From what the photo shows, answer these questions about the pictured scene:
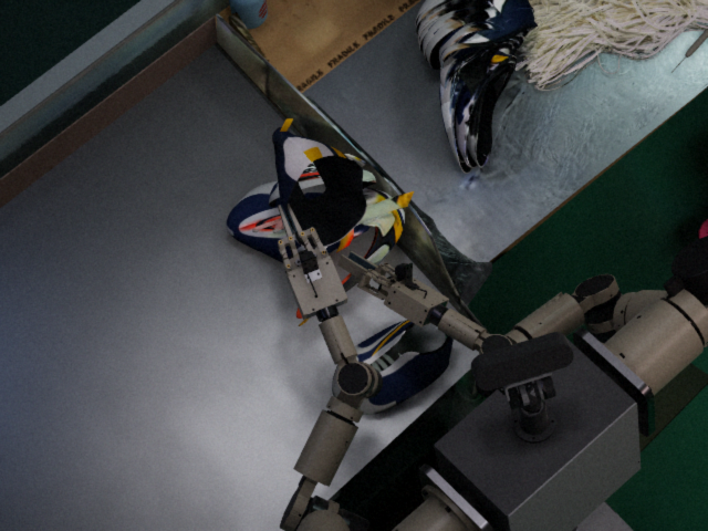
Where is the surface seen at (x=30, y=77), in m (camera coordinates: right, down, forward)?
(-0.625, -0.362, 4.849)

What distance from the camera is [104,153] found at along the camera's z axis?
15.534 feet

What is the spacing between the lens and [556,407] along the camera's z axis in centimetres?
404.5

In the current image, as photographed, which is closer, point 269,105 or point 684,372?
point 269,105

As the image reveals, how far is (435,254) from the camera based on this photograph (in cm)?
459.1

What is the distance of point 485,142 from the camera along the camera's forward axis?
15.505ft

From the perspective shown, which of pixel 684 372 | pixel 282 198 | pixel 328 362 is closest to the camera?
pixel 282 198

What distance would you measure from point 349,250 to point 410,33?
0.459 meters

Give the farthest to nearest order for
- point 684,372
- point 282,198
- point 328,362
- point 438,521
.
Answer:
point 684,372
point 328,362
point 282,198
point 438,521

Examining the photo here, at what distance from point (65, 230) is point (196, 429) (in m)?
0.460

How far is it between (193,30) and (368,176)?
1.719ft

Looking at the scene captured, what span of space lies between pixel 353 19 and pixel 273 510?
3.219 ft

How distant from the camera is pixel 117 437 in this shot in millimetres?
4547

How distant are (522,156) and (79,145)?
83.7 centimetres

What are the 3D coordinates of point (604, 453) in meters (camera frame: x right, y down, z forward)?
(0.407, 0.305, 4.081)

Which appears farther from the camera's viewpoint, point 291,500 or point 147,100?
point 147,100

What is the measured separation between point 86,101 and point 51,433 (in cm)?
63.7

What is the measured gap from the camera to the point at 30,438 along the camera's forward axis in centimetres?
454.5

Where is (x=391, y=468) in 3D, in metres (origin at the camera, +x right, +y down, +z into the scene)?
(0.076, 0.415, 5.130)

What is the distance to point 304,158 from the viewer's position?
4244mm

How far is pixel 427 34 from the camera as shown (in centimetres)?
468.6

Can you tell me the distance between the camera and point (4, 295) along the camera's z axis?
15.212 ft

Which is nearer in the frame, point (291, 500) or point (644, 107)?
point (291, 500)
